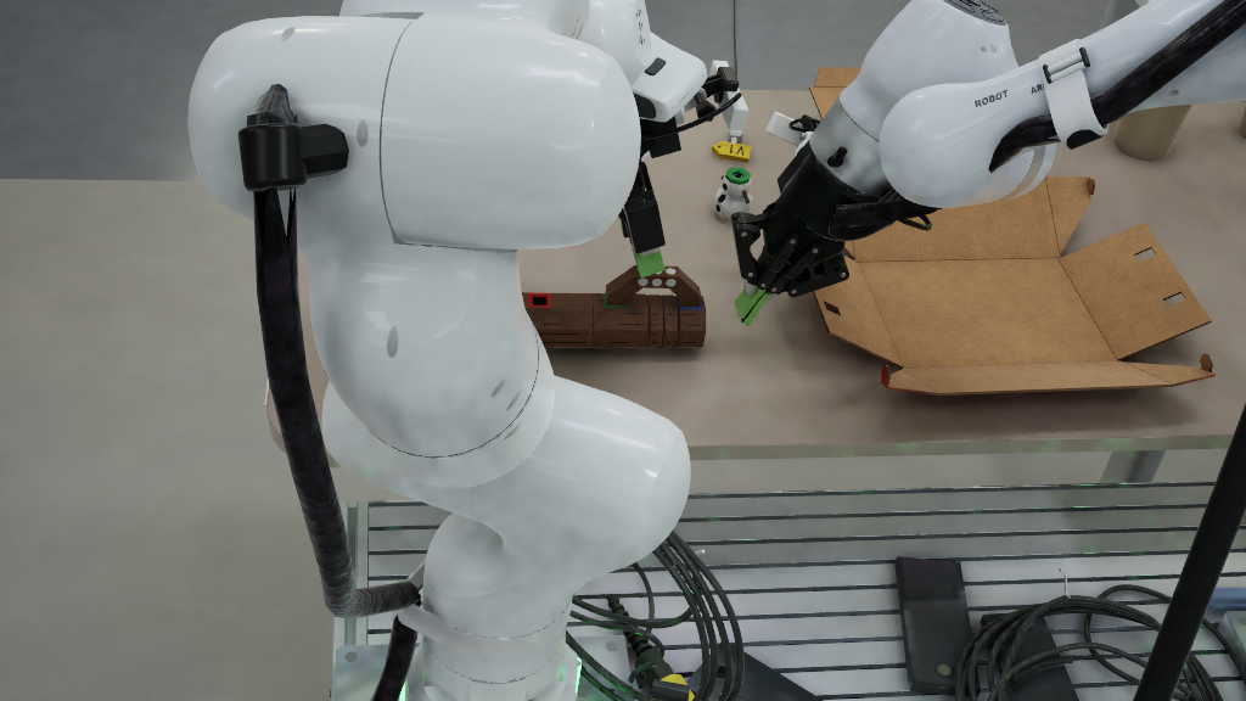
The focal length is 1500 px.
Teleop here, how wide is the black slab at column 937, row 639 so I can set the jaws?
0.2 feet
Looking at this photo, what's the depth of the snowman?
5.1 feet
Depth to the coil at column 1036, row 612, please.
4.5 feet
